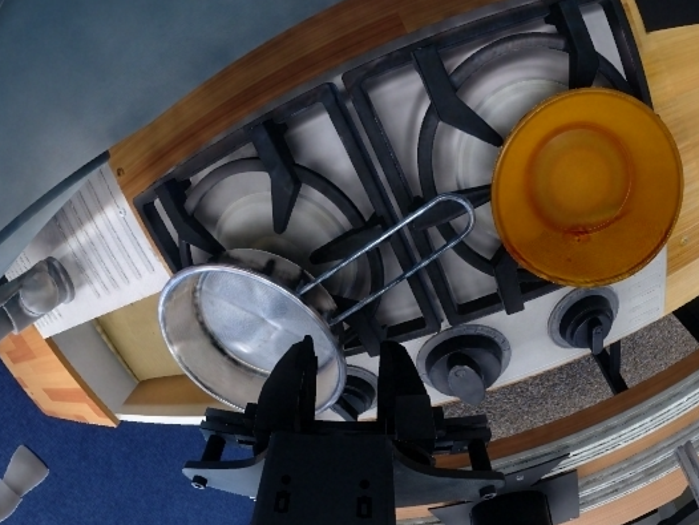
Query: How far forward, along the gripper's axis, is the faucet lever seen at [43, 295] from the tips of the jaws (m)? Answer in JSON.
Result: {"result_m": 0.039}
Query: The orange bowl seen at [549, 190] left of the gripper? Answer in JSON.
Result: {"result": false}
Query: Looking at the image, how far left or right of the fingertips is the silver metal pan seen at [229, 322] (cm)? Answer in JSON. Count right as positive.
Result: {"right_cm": -6.8}
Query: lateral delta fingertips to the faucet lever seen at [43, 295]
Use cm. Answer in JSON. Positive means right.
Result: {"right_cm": -24.8}
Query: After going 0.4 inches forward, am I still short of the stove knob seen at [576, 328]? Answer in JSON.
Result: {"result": true}
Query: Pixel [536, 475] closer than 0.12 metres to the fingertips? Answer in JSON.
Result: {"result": false}
